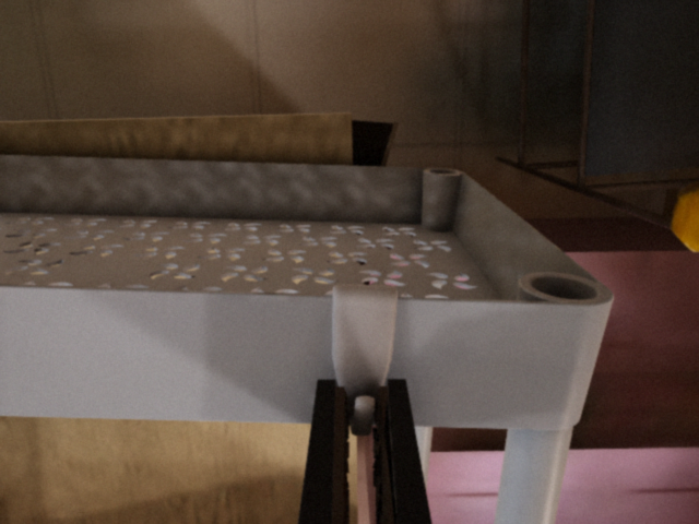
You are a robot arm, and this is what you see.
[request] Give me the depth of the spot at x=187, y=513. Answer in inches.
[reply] It's 15.3in away.
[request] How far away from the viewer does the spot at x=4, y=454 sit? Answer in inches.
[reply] Around 14.7in.
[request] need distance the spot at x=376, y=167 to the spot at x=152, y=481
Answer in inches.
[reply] Roughly 10.6in in a straight line.
